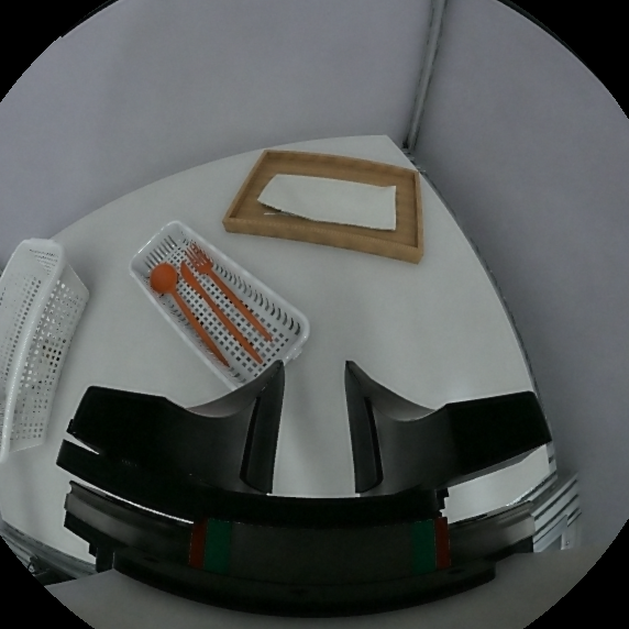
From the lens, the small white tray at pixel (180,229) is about 0.329 m away.
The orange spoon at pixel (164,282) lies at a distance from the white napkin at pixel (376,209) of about 0.323 m.
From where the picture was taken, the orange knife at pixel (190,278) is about 0.321 m away.
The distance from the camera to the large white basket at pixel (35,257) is 0.286 m.
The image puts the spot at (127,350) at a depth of 0.291 m.
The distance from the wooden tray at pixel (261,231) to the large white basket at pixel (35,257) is 0.472 m.
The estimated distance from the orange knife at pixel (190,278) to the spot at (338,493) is 0.319 m.
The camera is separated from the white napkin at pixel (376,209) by 0.357 m.
